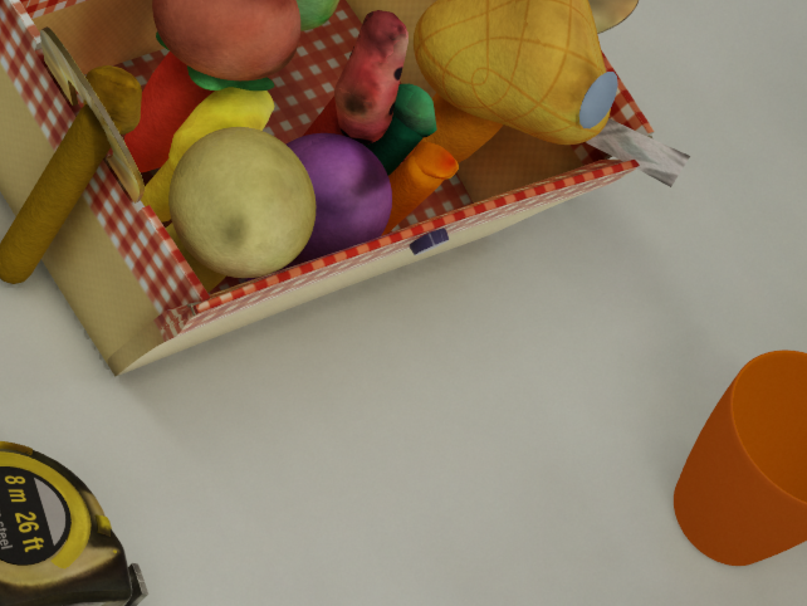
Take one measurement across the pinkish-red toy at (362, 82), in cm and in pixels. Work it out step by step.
Physical size ≈ 2.6 cm
Edges: (341, 71), (395, 100)
Size in pixels = sqrt((395 - 341)^2 + (100 - 71)^2) = 61 px
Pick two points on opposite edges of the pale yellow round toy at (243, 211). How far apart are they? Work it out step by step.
Physical size ≈ 6.0 cm
Edges: (196, 140), (281, 268)
Size in pixels = sqrt((281 - 196)^2 + (268 - 140)^2) = 154 px
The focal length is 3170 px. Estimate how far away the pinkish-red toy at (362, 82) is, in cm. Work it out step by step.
Distance = focal length * physical size / size in pixels = 3170 * 2.6 / 61 = 135.1 cm
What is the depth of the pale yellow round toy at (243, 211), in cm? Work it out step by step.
Distance = focal length * physical size / size in pixels = 3170 * 6.0 / 154 = 123.5 cm
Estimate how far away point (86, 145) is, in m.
1.25
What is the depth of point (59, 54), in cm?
124.1
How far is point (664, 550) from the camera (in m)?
1.38
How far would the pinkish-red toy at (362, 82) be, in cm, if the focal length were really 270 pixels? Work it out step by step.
Distance = focal length * physical size / size in pixels = 270 * 2.6 / 61 = 11.5 cm
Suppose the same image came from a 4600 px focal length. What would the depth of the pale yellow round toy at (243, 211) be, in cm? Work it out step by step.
Distance = focal length * physical size / size in pixels = 4600 * 6.0 / 154 = 179.2 cm
